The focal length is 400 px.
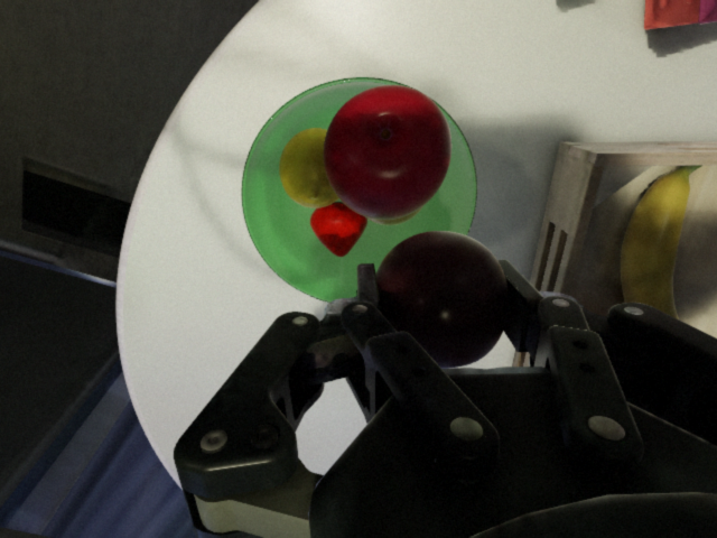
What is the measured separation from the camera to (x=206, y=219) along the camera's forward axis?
0.345 m

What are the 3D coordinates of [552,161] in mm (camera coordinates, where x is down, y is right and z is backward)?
(-88, 158, -334)

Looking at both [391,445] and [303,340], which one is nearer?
[391,445]

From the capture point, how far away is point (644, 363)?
122 millimetres

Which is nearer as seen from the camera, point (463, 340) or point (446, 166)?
point (463, 340)

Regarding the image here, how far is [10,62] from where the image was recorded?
3.937 feet

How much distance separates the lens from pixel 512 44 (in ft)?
0.970

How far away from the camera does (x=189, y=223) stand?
34.7 cm

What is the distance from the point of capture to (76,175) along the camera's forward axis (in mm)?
1358

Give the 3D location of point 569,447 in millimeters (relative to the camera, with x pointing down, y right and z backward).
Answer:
(33, 39, -76)

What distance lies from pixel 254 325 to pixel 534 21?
34.4 cm

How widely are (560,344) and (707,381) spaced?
0.037m

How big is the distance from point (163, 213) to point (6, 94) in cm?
141.9

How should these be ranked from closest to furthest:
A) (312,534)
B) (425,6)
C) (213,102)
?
(312,534) → (425,6) → (213,102)

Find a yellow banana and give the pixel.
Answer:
[668,196]

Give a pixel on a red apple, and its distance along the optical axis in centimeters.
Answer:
(400, 139), 21.0 centimeters

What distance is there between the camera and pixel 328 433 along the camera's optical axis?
46.2cm

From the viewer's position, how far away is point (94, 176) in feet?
4.469

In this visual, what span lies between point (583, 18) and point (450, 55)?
0.094 meters
